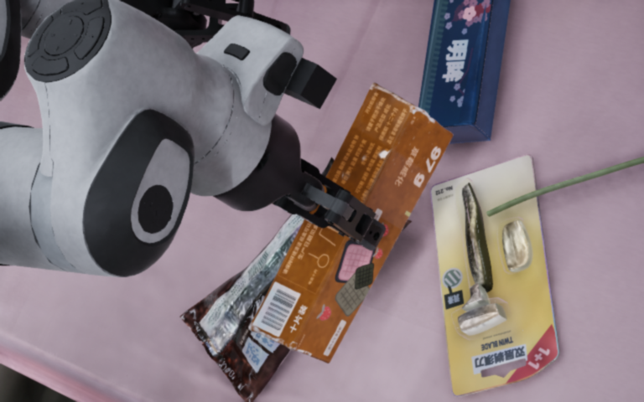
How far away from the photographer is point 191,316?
6.186 feet

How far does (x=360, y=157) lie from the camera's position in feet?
5.506

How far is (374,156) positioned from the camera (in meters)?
1.671

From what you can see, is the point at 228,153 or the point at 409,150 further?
the point at 409,150

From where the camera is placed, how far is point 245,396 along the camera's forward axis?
1852mm

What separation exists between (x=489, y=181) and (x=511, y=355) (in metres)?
0.155

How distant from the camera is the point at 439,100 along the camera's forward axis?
5.909 feet

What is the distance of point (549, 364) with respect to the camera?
1690 millimetres

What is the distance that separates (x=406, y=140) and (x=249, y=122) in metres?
0.187

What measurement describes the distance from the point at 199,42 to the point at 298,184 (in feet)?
0.762

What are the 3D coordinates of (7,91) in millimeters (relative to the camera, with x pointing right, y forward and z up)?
(-238, 1659, 83)

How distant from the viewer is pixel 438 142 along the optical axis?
169.1 centimetres

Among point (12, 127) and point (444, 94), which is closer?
point (12, 127)

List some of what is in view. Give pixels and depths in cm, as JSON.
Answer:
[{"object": "brown cookie box", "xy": [320, 260], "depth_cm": 166.8}, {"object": "yellow razor package", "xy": [496, 306], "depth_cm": 171.3}]

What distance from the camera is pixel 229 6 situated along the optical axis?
1.761m

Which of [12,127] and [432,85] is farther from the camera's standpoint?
[432,85]

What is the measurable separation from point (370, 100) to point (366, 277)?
0.136 metres

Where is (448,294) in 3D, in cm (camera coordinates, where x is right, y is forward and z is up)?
(10.2, 176.7, -7.5)
